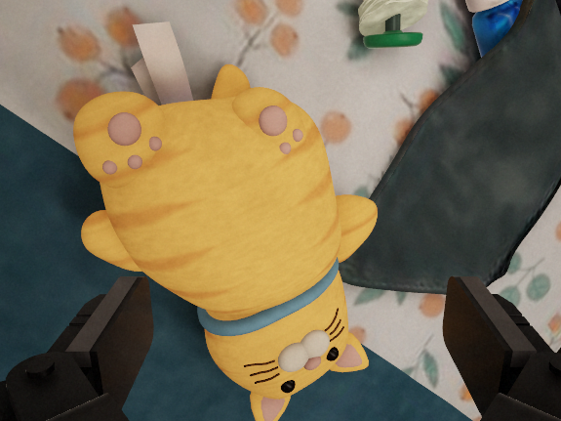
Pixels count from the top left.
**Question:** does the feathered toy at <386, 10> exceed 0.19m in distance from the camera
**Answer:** yes

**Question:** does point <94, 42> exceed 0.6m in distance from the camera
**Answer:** no

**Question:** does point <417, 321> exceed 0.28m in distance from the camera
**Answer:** yes

